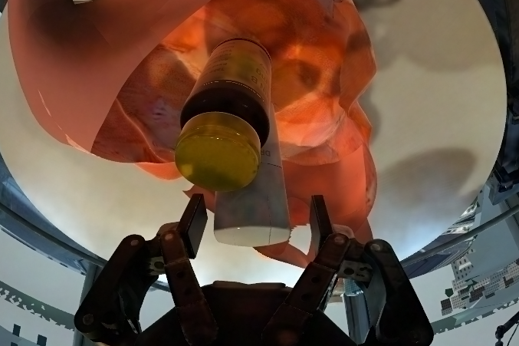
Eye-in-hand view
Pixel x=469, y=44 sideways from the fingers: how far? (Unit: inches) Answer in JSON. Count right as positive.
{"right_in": 7.5}
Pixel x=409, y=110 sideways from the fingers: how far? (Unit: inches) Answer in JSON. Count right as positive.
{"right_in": 5.8}
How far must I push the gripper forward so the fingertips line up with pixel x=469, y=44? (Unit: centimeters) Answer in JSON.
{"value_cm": 6.1}
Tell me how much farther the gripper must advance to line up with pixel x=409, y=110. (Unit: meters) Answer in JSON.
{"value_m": 0.089}
